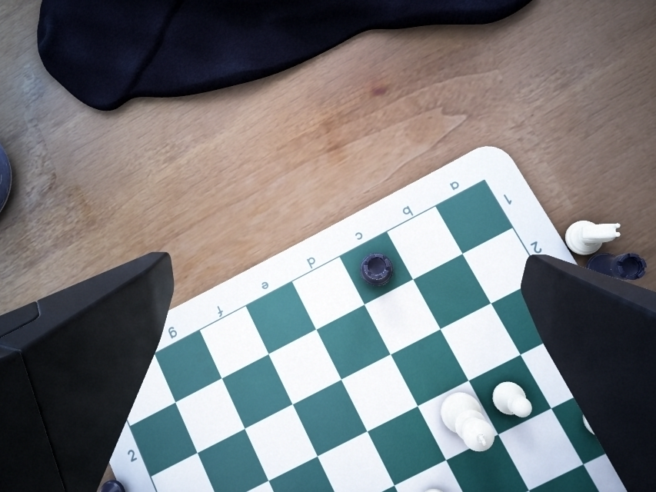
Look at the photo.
what's the real distance the white chess king at (463, 418) to the spot at pixel (561, 225)
Report lengths in m.
Answer:
Straight line: 0.149 m.
Depth-wise, which is further back, the white chess king at (463, 418) or the spot at pixel (268, 191)?
Answer:
The spot at pixel (268, 191) is deeper.
the depth at the spot at pixel (403, 11)? Report lengths in m.
Answer:
Around 0.333 m.
Measure the straight-line distance from the black rook at (375, 267) to the spot at pixel (5, 291). Report lengths in m.
Answer:
Approximately 0.291 m.
Distance from the spot at pixel (561, 301) to the spot at pixel (349, 324)? Report lengths in m.
Answer:
Somewhere around 0.230 m.
Is the spot at pixel (561, 301) less than 0.2 m away from where the picture was taken?
Answer:
Yes.
